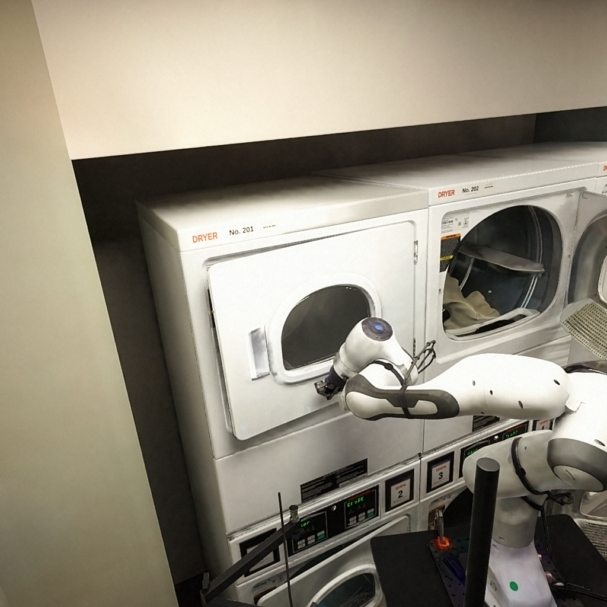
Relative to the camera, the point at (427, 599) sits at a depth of 117.7 cm.
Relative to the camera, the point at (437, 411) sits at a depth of 85.5 cm.
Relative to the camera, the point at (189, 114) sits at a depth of 95.0 cm.
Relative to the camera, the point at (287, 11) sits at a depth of 96.8 cm.
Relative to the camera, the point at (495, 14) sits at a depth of 118.1 cm.
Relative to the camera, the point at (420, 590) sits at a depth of 120.0 cm.
